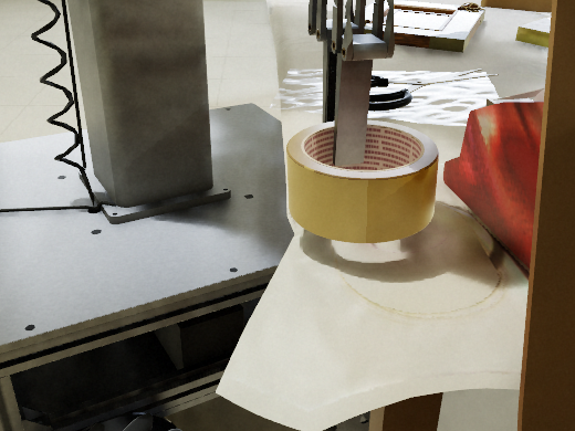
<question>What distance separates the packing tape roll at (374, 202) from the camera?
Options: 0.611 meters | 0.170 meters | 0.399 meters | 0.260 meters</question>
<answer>0.399 meters</answer>
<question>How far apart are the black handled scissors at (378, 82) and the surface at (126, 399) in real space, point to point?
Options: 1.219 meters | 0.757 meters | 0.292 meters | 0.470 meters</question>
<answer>0.470 meters</answer>
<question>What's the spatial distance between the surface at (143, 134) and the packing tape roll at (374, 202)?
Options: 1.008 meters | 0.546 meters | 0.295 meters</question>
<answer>0.546 meters</answer>
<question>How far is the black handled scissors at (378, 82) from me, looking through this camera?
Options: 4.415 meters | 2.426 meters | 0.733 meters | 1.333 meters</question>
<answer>0.733 meters</answer>
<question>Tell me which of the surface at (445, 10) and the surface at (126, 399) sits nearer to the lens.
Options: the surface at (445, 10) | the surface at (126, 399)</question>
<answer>the surface at (126, 399)</answer>
